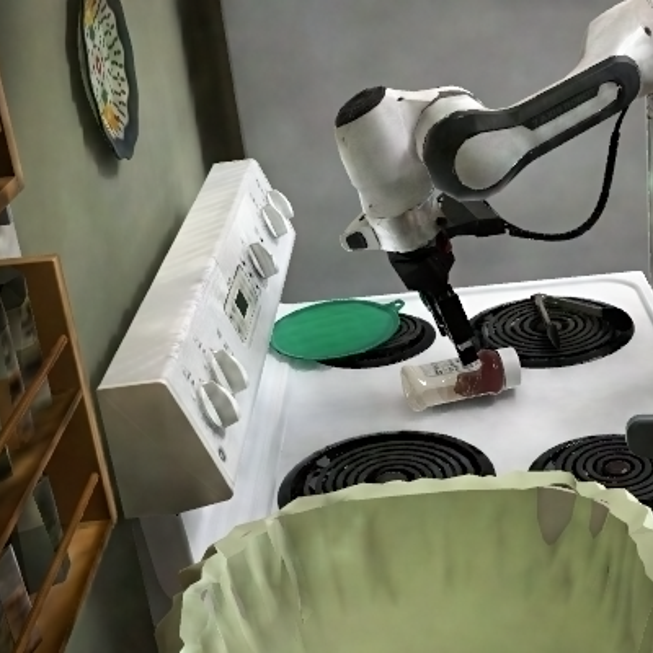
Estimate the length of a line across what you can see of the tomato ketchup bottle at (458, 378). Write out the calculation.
Actual size ~ 13.5 cm
Edge pixels: (403, 390), (504, 369)
Size in pixels = sqrt((504 - 403)**2 + (390 - 369)**2) = 103 px
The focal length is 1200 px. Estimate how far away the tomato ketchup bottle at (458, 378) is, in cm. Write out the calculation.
Depth = focal length * actual size / size in pixels = 1200 * 13.5 / 103 = 157.3 cm
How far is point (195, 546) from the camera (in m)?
1.211
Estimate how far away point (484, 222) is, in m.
1.404
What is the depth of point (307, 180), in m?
2.039
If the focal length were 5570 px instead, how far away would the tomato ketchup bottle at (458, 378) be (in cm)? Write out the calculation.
Depth = focal length * actual size / size in pixels = 5570 * 13.5 / 103 = 730.0 cm
